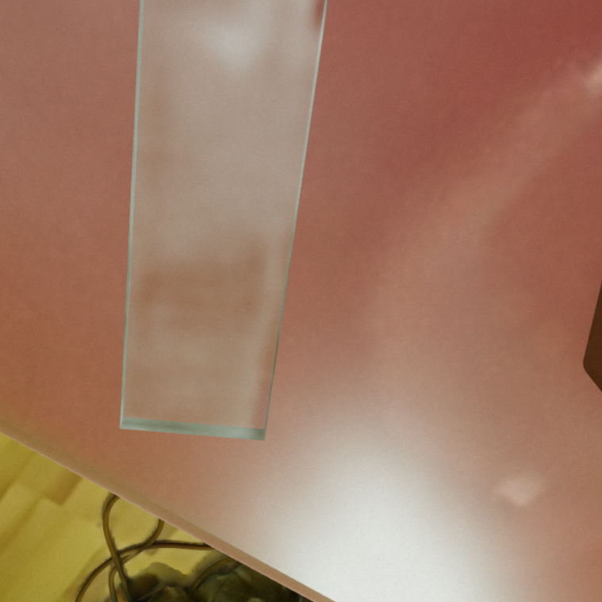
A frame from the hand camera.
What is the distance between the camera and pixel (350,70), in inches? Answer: That's 4.0 inches.
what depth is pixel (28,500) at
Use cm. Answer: Depth: 75.3 centimetres.
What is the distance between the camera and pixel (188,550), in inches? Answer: Somewhere near 31.4 inches.
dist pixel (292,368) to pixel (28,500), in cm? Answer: 73.9 centimetres or so.
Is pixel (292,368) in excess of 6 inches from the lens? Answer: no
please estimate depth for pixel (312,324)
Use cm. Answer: The camera is 11.7 centimetres from pixel (312,324).
